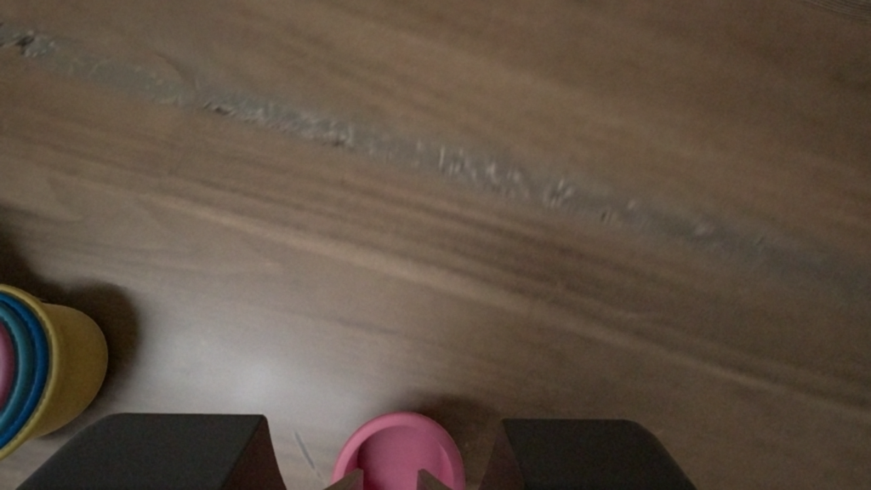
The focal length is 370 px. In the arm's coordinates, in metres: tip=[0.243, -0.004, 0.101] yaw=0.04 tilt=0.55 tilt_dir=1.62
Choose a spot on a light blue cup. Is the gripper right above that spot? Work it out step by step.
Light blue cup: at (25, 349)
Where the gripper would land: (394, 426)
Gap right in the picture ≈ -0.164 m
Gap up in the picture ≈ 0.042 m
Picture right, in the arm's axes = (cos(yaw), sin(yaw)) = (cos(0.04), sin(0.04)) = (0.999, 0.040)
Picture up, in the arm's axes = (-sin(yaw), cos(yaw)) = (-0.040, 0.999)
Move = gap right × picture right + gap up × picture up = -0.164 × (0.999, 0.040) + 0.042 × (-0.040, 0.999) = (-0.166, 0.035) m
New position = tip + move = (0.243, -0.004) + (-0.166, 0.035) = (0.077, 0.031) m
Distance to move = √((-0.166)² + 0.035²) = 0.170 m
Lined up (within 0.02 m)? 0.170 ≥ 0.02, so no
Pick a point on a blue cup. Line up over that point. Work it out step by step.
Blue cup: at (39, 359)
Where the gripper would land: (394, 426)
Gap right in the picture ≈ -0.161 m
Gap up in the picture ≈ 0.036 m
Picture right, in the arm's axes = (cos(yaw), sin(yaw)) = (cos(0.04), sin(0.04)) = (0.999, 0.040)
Picture up, in the arm's axes = (-sin(yaw), cos(yaw)) = (-0.040, 0.999)
Move = gap right × picture right + gap up × picture up = -0.161 × (0.999, 0.040) + 0.036 × (-0.040, 0.999) = (-0.162, 0.030) m
New position = tip + move = (0.243, -0.004) + (-0.162, 0.030) = (0.081, 0.026) m
Distance to move = √((-0.162)² + 0.030²) = 0.165 m
Lined up before moving (within 0.02 m)? 0.165 ≥ 0.02, so no
